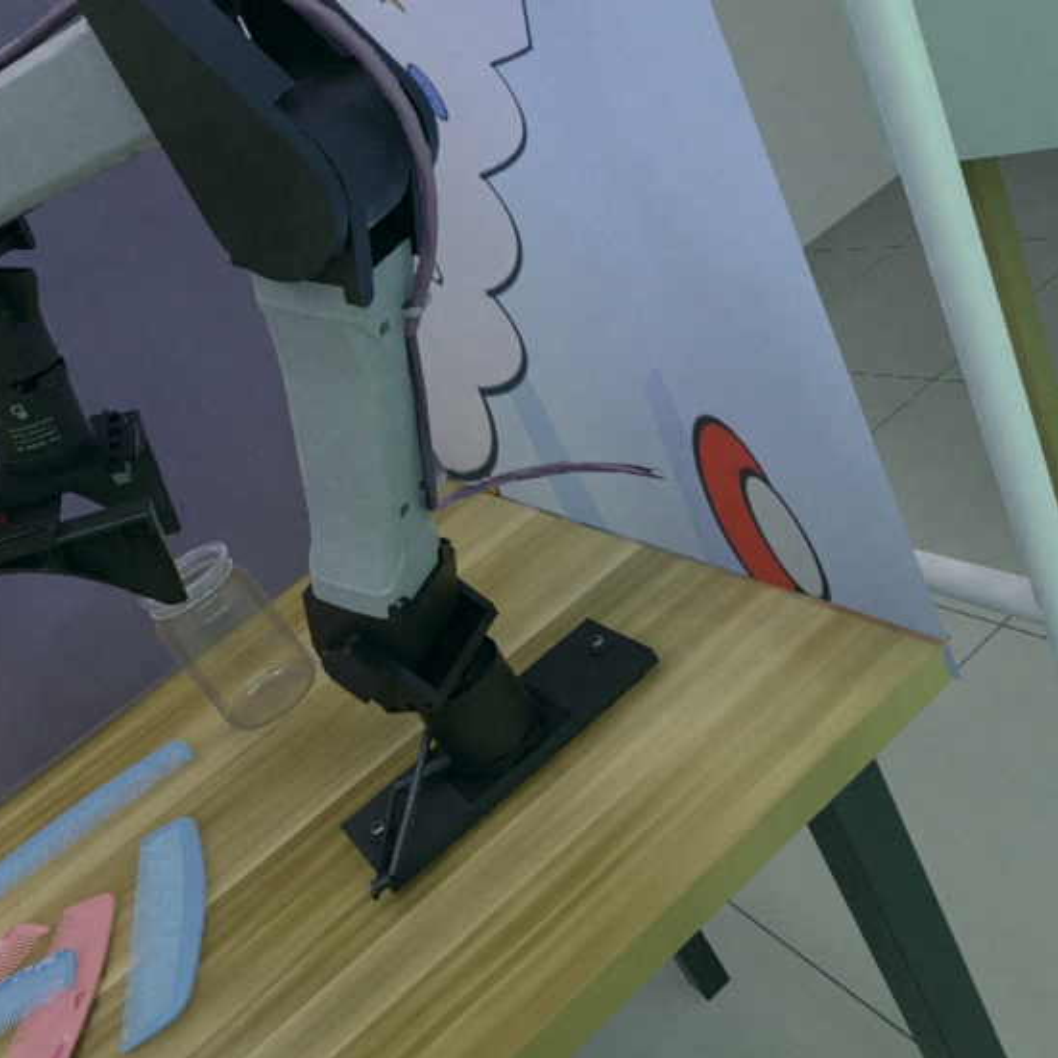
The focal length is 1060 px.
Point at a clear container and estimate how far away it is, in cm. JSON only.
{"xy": [260, 665], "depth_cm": 80.6}
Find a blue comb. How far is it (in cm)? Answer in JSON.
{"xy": [179, 934], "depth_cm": 65.9}
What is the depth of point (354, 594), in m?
0.560
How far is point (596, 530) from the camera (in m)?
0.833
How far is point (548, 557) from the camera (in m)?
0.834
